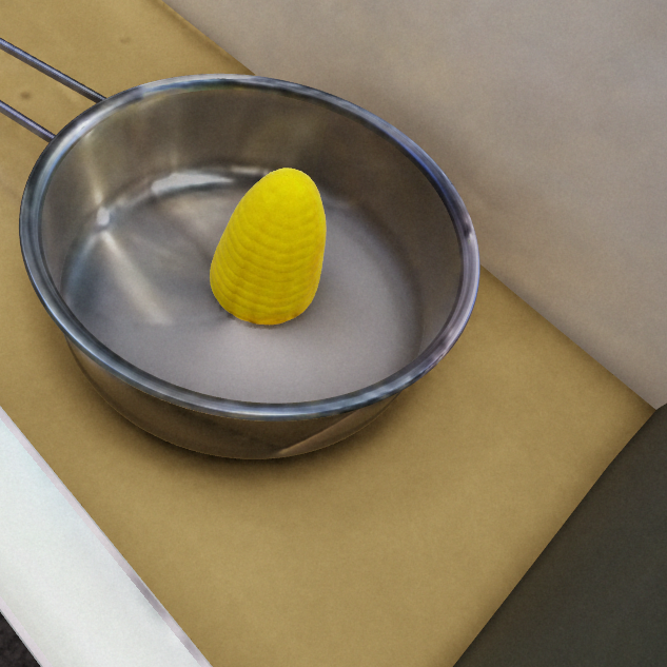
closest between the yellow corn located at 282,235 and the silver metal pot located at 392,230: The yellow corn
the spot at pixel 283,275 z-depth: 6.5 inches
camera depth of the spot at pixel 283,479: 6.1 inches
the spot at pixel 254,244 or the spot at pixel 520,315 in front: The spot at pixel 254,244
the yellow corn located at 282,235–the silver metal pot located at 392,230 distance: 2.0 inches
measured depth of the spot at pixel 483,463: 6.8 inches
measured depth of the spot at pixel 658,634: 3.4 inches
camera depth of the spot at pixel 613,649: 3.6 inches
